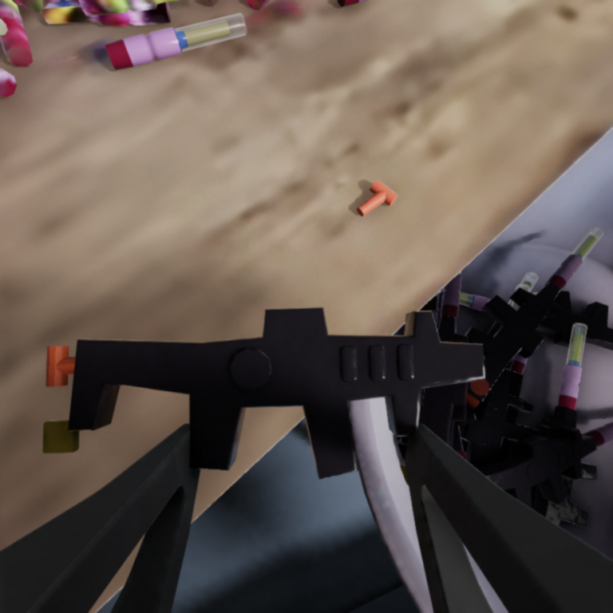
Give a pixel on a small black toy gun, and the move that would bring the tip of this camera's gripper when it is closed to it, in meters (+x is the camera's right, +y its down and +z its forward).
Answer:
[325,362], offset (0.006, -0.022, -0.007)

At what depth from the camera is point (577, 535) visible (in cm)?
28.2

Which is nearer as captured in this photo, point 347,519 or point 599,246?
point 599,246

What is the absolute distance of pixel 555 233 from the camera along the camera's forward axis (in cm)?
32.9

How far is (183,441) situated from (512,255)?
32.4cm

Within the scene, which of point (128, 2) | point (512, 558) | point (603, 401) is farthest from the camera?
point (603, 401)

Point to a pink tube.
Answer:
(160, 45)

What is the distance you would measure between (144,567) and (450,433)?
0.21 meters

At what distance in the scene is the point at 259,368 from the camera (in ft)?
0.32

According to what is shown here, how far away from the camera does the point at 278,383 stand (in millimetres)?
100

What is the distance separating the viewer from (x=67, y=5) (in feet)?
0.64

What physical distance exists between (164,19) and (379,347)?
0.19 m

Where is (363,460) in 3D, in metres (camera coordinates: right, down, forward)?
(0.025, 0.068, 0.179)

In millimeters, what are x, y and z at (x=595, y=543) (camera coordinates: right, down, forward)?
(200, 164, 281)

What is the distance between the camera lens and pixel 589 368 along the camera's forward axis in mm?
316

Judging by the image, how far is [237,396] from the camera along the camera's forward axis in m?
0.10

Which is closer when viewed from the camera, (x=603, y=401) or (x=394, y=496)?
(x=394, y=496)

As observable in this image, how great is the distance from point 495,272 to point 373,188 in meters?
0.20

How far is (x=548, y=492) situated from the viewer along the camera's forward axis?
262mm
